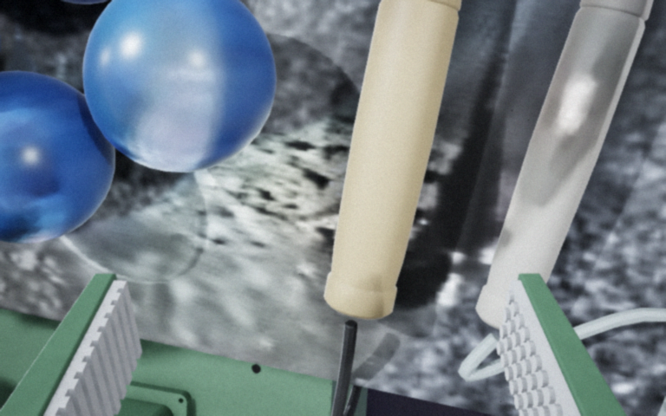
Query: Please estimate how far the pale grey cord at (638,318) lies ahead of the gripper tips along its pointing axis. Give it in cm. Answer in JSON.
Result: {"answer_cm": 3.5}
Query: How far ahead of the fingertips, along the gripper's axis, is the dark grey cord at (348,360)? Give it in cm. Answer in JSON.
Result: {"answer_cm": 4.2}
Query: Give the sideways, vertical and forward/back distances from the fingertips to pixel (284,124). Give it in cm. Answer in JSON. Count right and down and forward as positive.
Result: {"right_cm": -1.5, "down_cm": -0.4, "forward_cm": 9.5}
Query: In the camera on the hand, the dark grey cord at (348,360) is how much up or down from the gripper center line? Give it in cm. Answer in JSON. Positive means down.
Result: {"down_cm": 7.0}
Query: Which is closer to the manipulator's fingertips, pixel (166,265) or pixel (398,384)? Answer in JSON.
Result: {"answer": "pixel (398,384)"}
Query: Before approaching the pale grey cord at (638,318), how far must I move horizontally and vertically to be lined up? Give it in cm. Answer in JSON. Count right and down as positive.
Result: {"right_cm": 10.9, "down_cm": 4.3}
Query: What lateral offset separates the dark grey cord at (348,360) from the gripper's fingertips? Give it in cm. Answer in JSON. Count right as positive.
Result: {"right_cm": 0.9}
